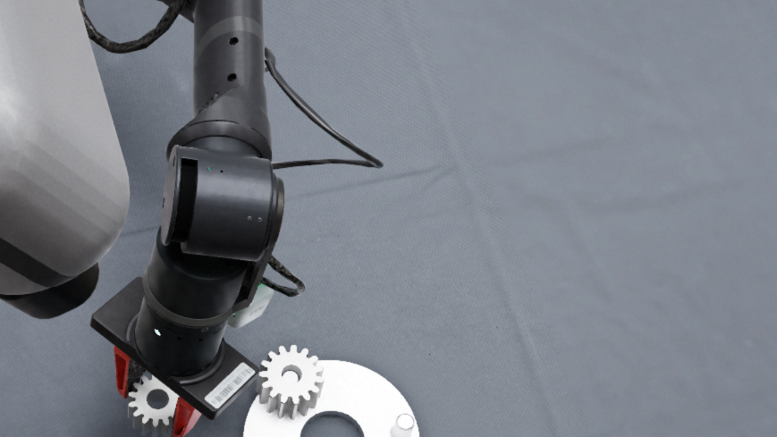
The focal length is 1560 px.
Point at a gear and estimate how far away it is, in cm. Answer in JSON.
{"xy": [282, 399], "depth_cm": 118.2}
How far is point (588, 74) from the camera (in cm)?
140.7
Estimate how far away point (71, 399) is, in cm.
119.6
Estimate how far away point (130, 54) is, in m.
1.33
